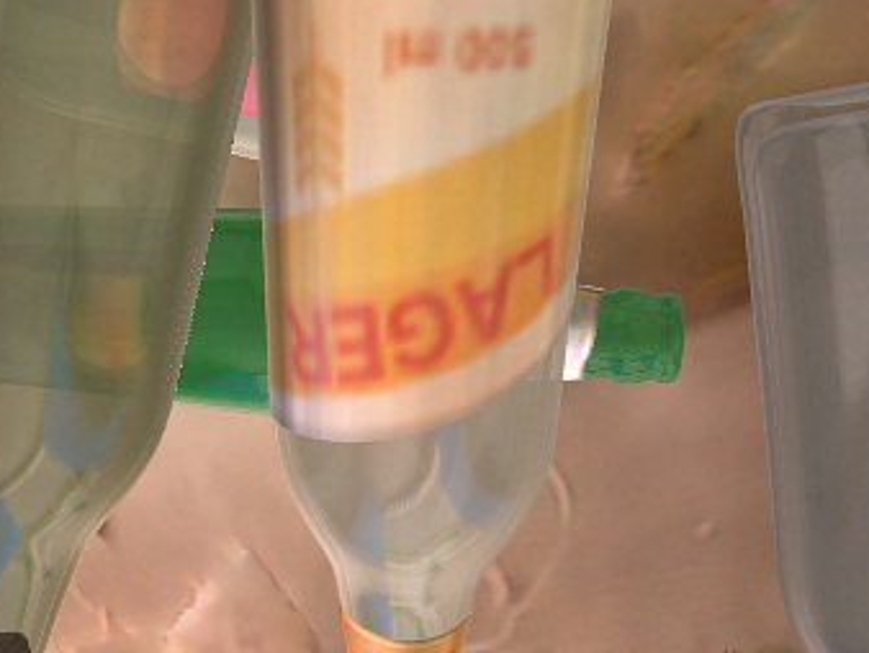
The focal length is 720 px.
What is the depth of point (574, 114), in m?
0.131
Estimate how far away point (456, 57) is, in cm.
11.8
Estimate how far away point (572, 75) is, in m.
0.127
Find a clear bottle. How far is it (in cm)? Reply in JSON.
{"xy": [394, 93], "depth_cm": 12.2}
